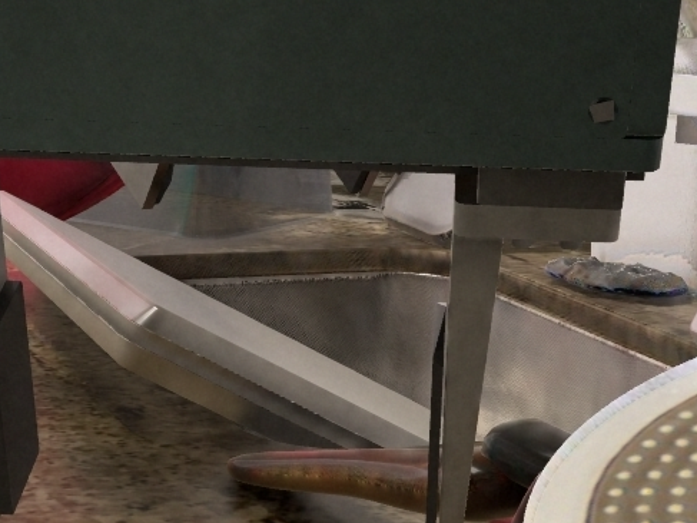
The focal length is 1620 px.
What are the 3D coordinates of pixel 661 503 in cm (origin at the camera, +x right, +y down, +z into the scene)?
(7.7, 5.9, 39.7)

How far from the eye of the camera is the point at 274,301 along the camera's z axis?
44.19 inches

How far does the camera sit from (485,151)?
258 mm

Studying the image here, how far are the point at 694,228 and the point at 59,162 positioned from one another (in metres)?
0.408

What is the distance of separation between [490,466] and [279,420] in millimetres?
233

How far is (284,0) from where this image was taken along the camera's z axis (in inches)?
9.79

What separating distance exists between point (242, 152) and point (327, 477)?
29.6cm

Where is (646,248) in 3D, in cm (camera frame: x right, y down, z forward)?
(18.7, -0.8, 102.7)

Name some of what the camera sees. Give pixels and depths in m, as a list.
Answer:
- grey scrubber (624,284): 0.981 m

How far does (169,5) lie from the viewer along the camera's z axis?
0.821 ft

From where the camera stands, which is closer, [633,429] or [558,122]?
[558,122]

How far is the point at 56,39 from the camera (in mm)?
254

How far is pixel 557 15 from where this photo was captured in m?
0.247

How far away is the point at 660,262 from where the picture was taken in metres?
1.017

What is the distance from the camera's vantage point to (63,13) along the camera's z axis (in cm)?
25.2

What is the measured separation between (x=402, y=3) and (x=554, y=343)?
2.566 feet

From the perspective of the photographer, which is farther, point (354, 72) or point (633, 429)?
point (633, 429)
